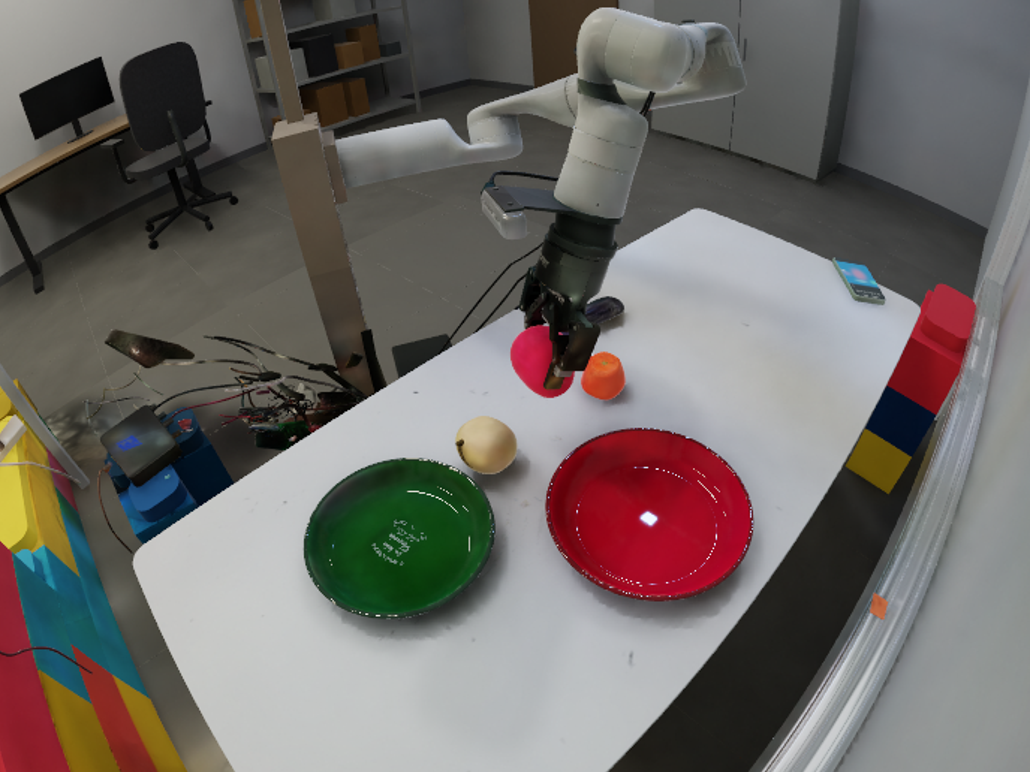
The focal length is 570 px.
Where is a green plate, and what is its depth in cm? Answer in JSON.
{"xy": [375, 515], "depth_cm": 69.5}
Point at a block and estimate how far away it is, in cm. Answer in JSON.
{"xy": [123, 666], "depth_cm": 102.9}
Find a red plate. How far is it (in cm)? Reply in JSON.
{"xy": [648, 519], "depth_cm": 64.7}
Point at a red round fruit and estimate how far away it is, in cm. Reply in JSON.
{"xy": [539, 352], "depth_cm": 63.8}
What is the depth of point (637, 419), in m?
0.772
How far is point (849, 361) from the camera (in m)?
0.818
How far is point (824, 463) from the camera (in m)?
0.678
